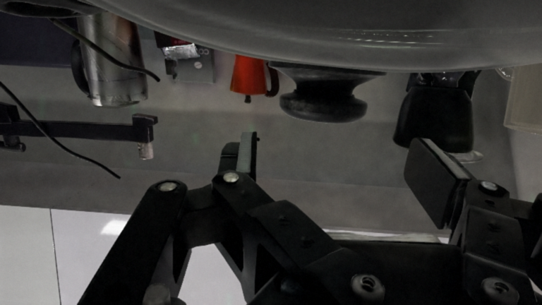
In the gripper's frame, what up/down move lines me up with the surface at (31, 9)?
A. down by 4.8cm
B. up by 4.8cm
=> B. up by 4.8cm
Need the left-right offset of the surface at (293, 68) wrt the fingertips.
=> left by 1.6cm
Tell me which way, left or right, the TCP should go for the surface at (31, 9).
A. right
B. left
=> B. left
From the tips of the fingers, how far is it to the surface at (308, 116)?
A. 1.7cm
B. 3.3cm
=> A. 1.7cm
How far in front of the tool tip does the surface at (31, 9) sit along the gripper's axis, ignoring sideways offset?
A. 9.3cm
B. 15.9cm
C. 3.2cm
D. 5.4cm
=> A. 9.3cm
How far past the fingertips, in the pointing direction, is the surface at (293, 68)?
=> 1.3cm
